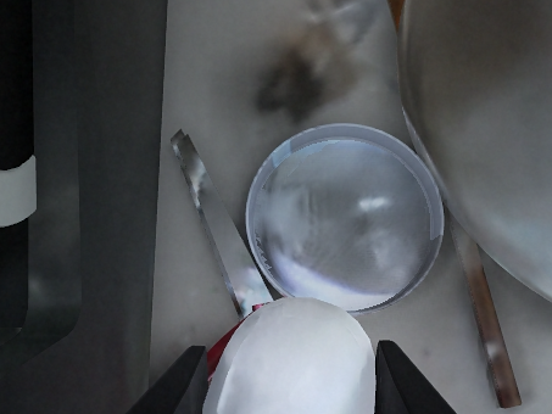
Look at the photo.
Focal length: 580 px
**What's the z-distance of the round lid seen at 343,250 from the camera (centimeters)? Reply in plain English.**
The distance from the camera to the round lid seen at 343,250 is 21.1 cm.

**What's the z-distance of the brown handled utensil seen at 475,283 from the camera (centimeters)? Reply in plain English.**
The distance from the camera to the brown handled utensil seen at 475,283 is 20.3 cm.

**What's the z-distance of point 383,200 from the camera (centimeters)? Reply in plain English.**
The distance from the camera to point 383,200 is 21.5 cm.

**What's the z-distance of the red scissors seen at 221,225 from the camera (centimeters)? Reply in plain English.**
The distance from the camera to the red scissors seen at 221,225 is 21.1 cm.

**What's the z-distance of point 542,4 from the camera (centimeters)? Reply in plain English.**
The distance from the camera to point 542,4 is 13.9 cm.

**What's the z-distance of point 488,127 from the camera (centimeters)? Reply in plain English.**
The distance from the camera to point 488,127 is 16.5 cm.

